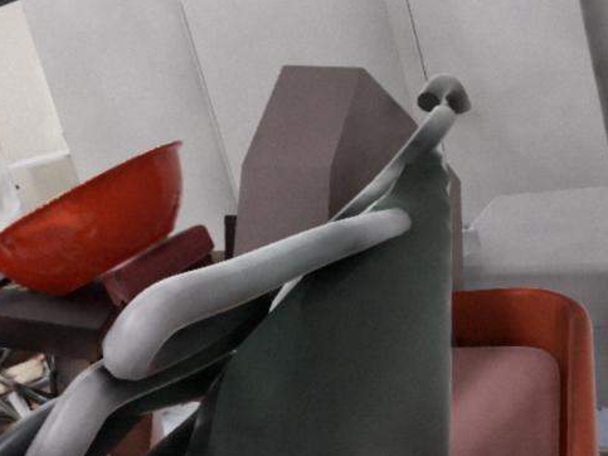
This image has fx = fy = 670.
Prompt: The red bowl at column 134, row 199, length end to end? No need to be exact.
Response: 13 cm or so.

